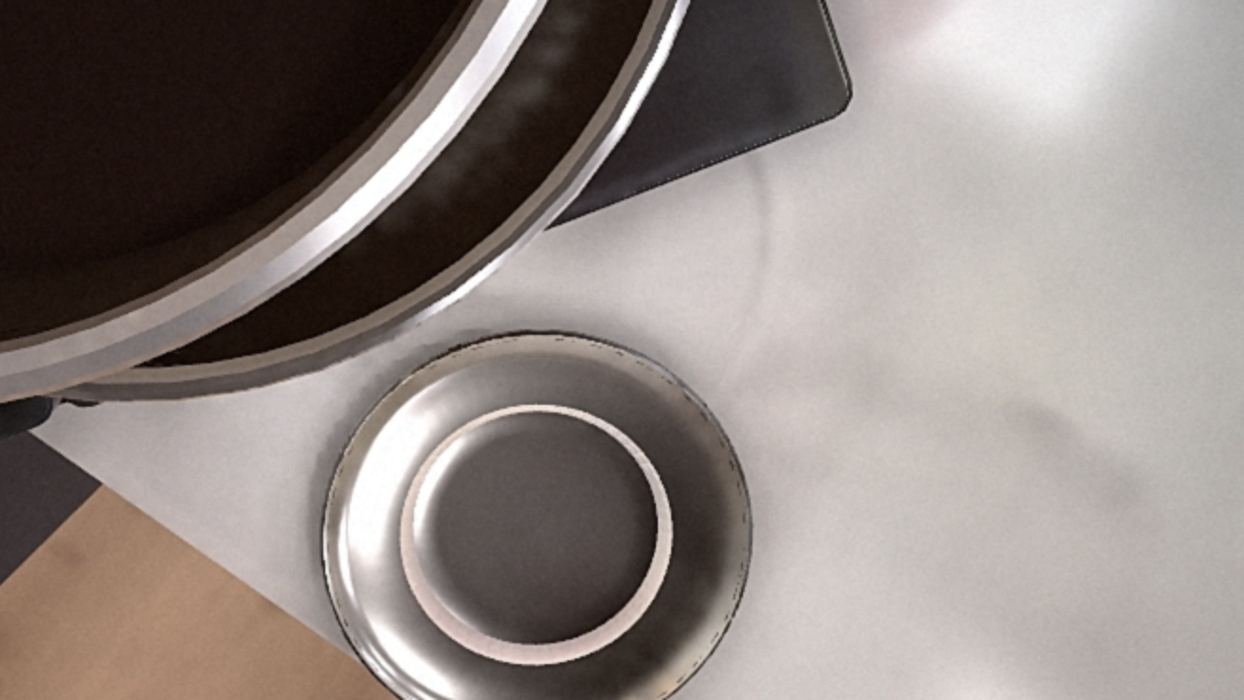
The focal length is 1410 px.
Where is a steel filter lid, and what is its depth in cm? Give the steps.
Location: (598, 515)
Edge pixels: (390, 692), (682, 380)
Apparent size = sqrt((682 - 390)^2 + (692 - 380)^2) = 427 px
Real size: about 7.3 cm
Depth = focal length * real size / apparent size = 1410 * 7.3 / 427 = 24.1 cm
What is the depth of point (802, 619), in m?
0.250
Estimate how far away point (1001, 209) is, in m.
0.233
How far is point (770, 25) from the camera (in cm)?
20.3
